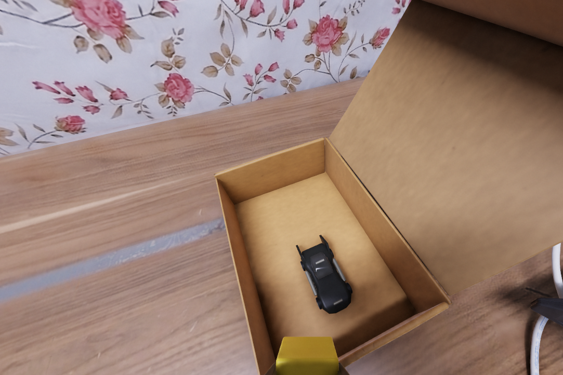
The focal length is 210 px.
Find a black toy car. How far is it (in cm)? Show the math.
Position in the image: (326, 277)
Endpoints: (308, 282), (340, 268)
Size in pixels = √((340 - 308)² + (282 - 268)²) = 35 px
Real size ≈ 3.5 cm
Depth = focal length · real size / size in pixels = 210 · 3.5 / 35 = 21.0 cm
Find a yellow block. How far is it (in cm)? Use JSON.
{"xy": [306, 371], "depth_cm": 8.2}
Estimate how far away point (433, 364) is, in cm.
17.9
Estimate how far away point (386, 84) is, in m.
0.193
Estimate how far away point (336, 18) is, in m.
0.382
